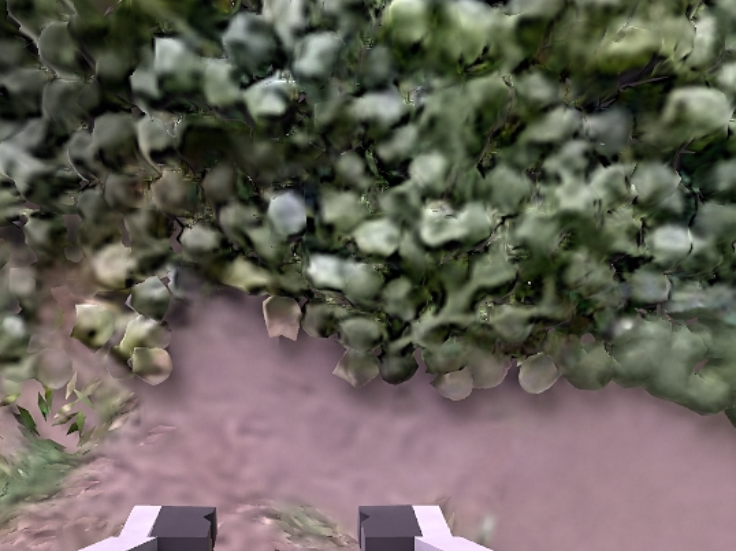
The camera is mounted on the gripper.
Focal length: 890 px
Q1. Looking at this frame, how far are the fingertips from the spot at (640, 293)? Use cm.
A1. 15

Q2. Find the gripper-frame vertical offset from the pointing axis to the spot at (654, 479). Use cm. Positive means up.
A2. -3

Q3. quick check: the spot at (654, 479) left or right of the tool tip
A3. right

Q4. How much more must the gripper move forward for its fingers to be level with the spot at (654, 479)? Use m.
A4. 0.11

